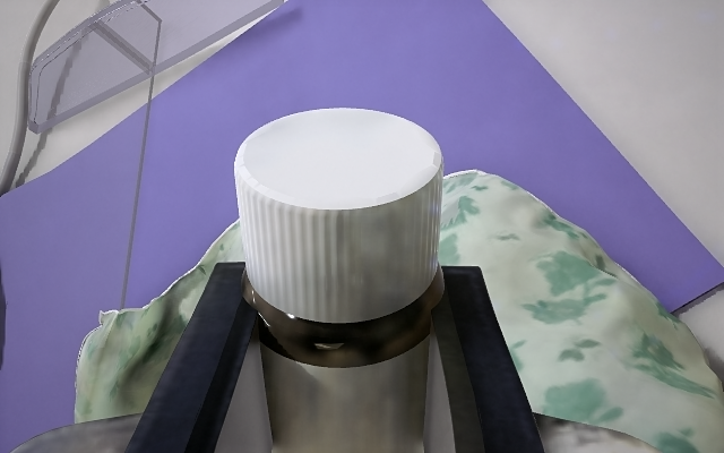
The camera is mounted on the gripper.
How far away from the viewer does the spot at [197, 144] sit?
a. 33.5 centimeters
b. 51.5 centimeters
a.
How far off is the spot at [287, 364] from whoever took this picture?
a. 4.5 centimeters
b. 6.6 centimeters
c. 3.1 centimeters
b.
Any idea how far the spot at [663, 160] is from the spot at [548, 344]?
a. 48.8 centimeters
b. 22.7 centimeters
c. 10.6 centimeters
c.
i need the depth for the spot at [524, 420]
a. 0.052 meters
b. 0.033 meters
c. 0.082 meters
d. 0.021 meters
a.
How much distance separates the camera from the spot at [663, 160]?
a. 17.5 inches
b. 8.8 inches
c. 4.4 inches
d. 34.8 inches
b.
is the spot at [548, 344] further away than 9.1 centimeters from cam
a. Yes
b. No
a.
